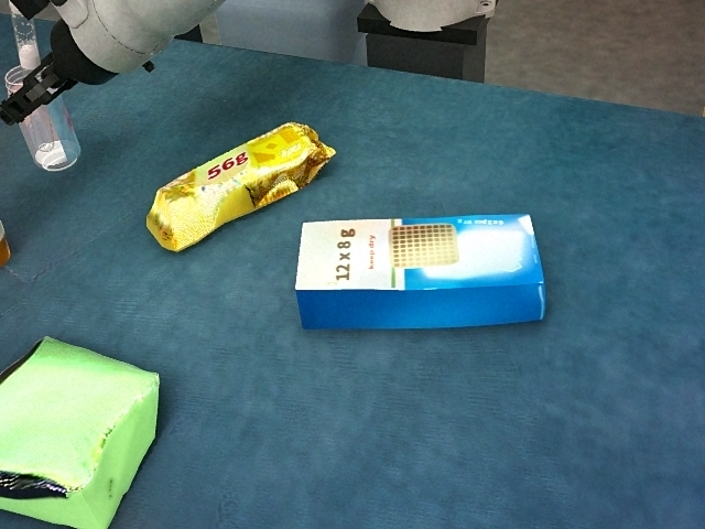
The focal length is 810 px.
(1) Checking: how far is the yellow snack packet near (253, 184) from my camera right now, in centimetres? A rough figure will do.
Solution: I'd say 85 cm.
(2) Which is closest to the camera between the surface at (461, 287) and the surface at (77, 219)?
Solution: The surface at (461, 287) is nearer the lens.
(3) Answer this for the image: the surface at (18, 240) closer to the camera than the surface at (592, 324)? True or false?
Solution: false
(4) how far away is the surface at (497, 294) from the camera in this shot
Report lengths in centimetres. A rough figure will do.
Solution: 70 cm.
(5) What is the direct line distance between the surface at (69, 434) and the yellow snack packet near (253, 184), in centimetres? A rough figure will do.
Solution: Around 33 cm.
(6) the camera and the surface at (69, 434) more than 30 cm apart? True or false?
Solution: true
